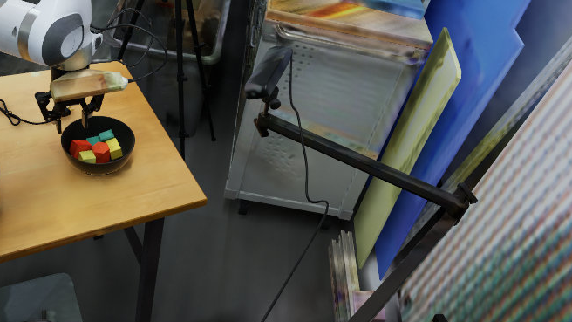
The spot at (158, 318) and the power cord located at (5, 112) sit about 2.9 feet from each other.
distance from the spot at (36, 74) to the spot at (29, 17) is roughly 2.2 feet
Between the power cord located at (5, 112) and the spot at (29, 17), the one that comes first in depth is the spot at (29, 17).
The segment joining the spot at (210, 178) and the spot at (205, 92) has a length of 1.2 feet.
